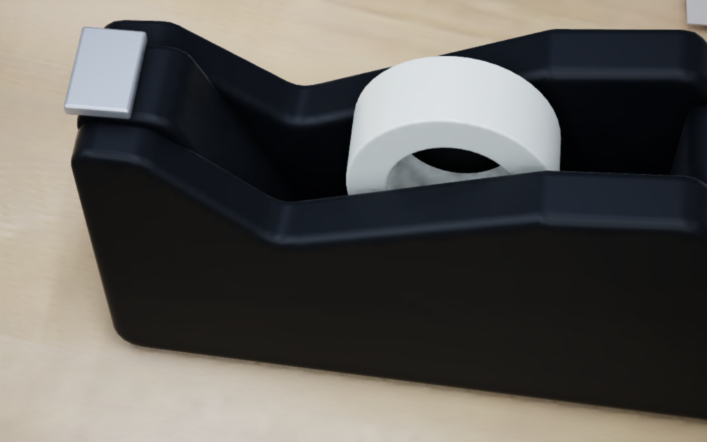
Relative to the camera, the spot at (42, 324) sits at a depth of 609 mm.
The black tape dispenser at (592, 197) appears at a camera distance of 560 mm.
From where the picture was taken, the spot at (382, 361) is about 596 mm away.
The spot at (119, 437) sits 589 mm from the camera.
